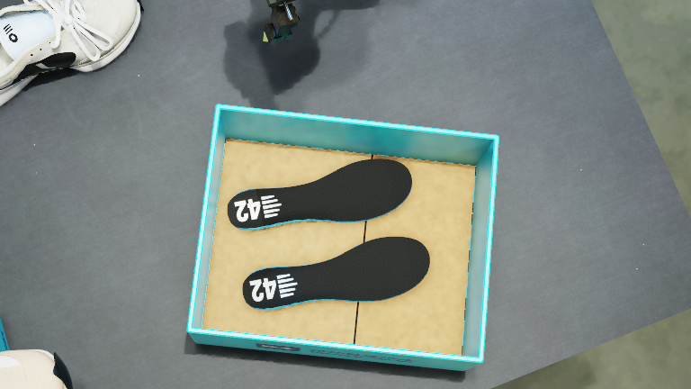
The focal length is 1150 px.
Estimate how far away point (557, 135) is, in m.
1.65
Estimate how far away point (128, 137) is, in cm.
161.7
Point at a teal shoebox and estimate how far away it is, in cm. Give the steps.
Pixel: (461, 172)
Edge pixels: (200, 222), (491, 255)
Apparent size = √((491 − 200)² + (255 − 222)²) = 293 px
Actual size ≈ 38.1 cm
Distance = focal length × actual size ÷ apparent size = 1150 × 38.1 ÷ 293 = 149.5 cm
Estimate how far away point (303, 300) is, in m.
1.56
